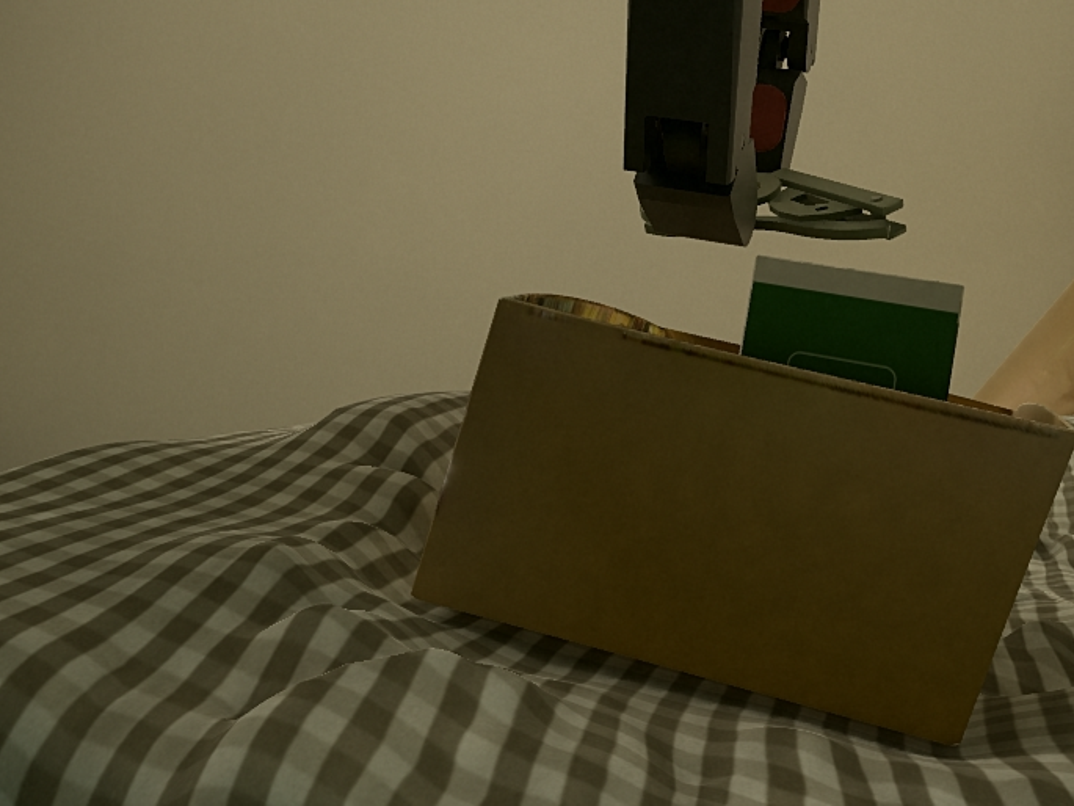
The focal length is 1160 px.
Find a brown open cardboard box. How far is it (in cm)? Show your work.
Pixel: (922, 557)
Endpoints: (459, 428), (1022, 582)
Span in the image = sqrt((1022 - 459)**2 + (582 - 428)**2) = 584 px
Actual span ~ 18.0 cm
Distance = focal length * actual span / span in the image = 1160 * 18.0 / 584 = 35.8 cm
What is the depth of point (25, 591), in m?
0.335
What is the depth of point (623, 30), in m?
2.363
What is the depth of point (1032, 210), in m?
2.065
